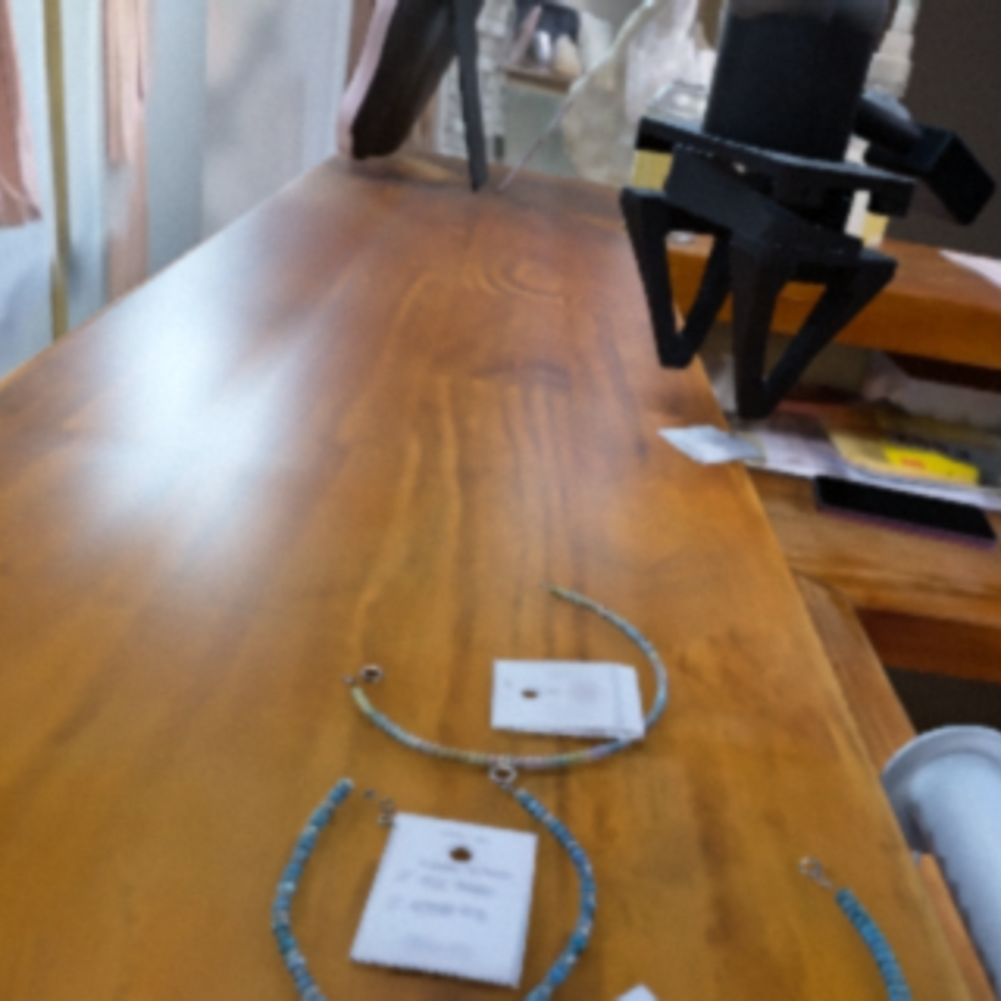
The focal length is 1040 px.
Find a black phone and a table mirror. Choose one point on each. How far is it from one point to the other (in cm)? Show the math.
Black phone: at (955, 520), depth ≈ 94.2 cm
Table mirror: at (395, 104), depth ≈ 93.0 cm
Offset across the image ≈ 62.7 cm
Depth offset = 94.2 - 93.0 = 1.2 cm
Straight-line distance = √(offset across the image² + depth offset²) = √(62.7² + 1.2²) = 62.7 cm
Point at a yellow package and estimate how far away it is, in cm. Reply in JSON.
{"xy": [921, 436], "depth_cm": 105.5}
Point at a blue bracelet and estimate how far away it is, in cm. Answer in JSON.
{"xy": [574, 852], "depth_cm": 21.5}
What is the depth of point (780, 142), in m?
0.38
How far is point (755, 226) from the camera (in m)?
0.36
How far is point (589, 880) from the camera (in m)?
0.21
